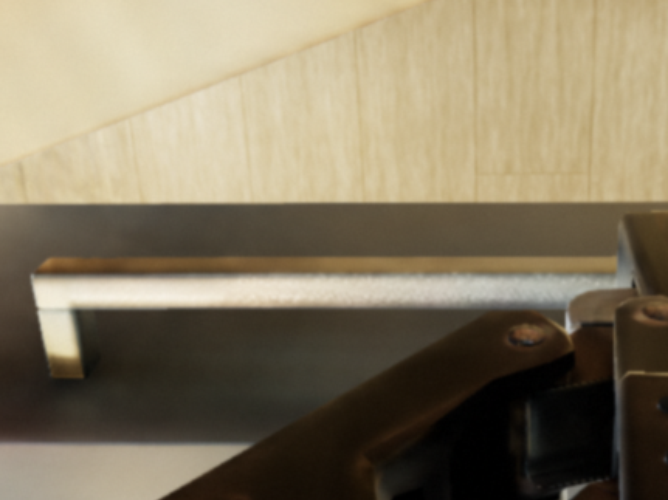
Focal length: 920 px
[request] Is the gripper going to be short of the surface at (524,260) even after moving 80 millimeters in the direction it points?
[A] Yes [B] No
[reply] B
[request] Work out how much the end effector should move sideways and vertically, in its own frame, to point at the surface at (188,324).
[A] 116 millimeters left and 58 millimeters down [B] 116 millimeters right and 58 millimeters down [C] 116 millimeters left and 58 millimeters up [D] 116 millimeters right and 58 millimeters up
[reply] A
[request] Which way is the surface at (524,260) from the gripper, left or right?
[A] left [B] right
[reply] A
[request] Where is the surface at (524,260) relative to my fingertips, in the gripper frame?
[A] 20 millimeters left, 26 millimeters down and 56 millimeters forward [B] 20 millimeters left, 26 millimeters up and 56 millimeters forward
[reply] A
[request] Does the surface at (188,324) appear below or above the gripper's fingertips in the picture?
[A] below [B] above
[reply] A
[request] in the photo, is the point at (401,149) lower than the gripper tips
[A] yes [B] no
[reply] B
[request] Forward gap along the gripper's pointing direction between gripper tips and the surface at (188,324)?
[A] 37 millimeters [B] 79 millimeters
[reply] B
